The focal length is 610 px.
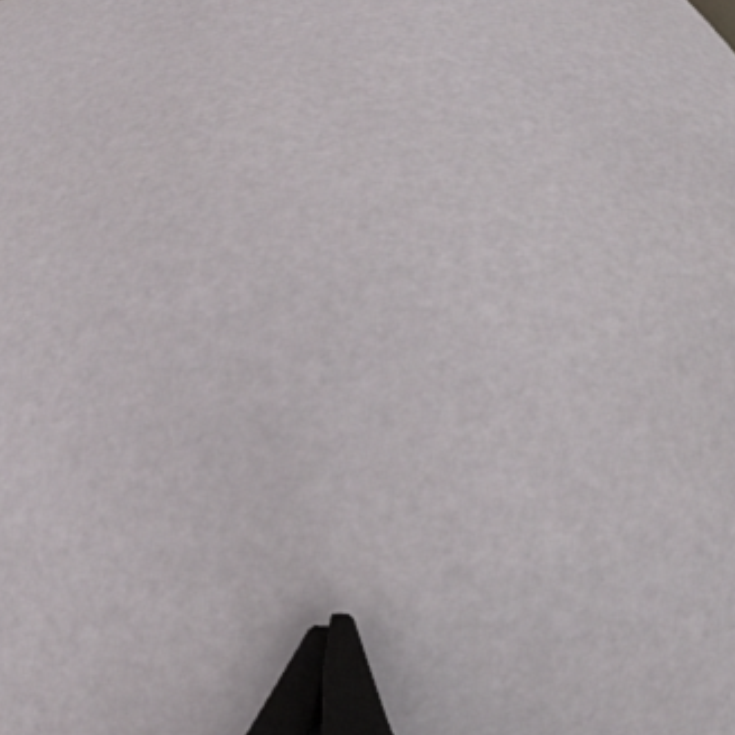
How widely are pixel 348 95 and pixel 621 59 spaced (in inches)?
3.51

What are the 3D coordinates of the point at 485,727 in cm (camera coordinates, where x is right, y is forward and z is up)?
(2.0, 9.2, -6.2)

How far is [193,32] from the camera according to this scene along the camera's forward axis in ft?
0.58

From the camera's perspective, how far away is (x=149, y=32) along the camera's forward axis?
180 millimetres

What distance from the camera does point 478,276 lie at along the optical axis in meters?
0.13

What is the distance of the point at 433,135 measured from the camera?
0.15 meters

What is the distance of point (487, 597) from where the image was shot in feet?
0.34

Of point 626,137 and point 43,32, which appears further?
point 43,32

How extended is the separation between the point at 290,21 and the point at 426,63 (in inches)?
1.98

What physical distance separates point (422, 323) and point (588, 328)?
3.6 centimetres

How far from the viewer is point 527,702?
94mm

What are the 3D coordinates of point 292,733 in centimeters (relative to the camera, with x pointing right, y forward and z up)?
(-0.9, 6.3, -4.3)

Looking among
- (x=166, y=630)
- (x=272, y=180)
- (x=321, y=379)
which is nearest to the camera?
(x=166, y=630)

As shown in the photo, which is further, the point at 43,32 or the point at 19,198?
the point at 43,32

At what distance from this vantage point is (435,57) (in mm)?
165

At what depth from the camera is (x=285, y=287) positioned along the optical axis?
129mm

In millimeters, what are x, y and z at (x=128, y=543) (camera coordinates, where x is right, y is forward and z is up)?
(-46, 108, -34)

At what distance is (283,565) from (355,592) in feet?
0.04

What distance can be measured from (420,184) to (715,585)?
110 mm

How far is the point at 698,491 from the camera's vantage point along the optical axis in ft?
0.35

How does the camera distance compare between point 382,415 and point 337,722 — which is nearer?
point 337,722

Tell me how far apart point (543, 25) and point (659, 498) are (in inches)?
5.97

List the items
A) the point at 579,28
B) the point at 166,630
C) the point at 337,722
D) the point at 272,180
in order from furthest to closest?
1. the point at 579,28
2. the point at 272,180
3. the point at 166,630
4. the point at 337,722
